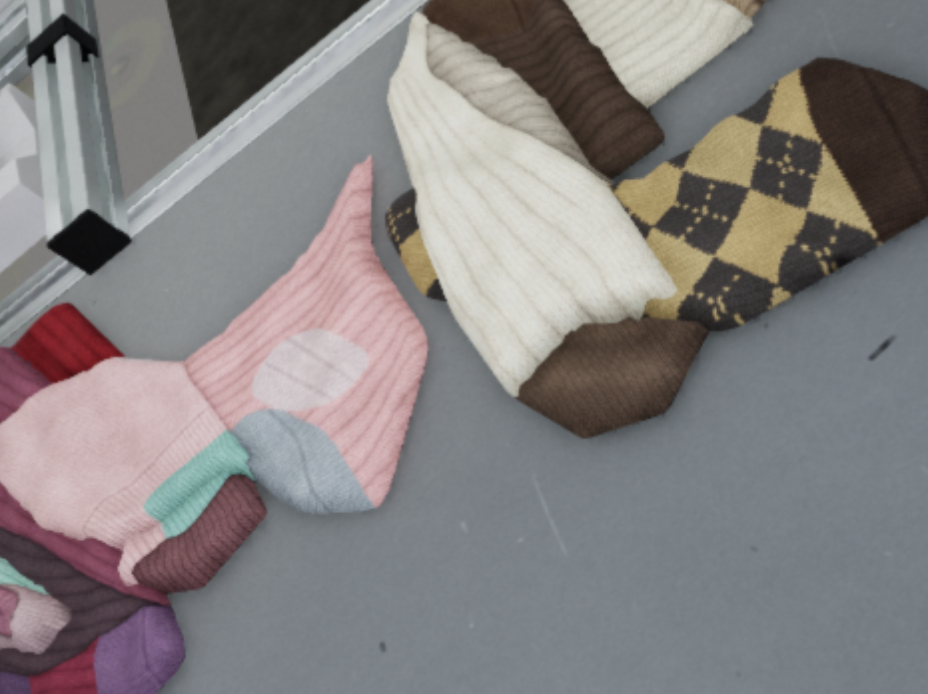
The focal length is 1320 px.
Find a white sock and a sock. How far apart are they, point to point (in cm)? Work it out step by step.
White sock: at (479, 130), depth ~ 52.9 cm
Sock: at (152, 557), depth ~ 52.2 cm
Difference in the image plane ~ 21.4 cm
Depth difference = 52.9 - 52.2 = 0.7 cm
Distance = sqrt(difference in the image plane**2 + depth difference**2) = sqrt(21.4**2 + 0.7**2) = 21.4 cm
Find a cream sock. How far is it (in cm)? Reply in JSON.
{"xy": [575, 18], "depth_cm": 52.6}
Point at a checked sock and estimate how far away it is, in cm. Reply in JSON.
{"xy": [795, 164], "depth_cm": 42.5}
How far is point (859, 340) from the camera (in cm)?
38.9
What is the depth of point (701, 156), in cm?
45.3
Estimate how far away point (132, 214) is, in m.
0.68
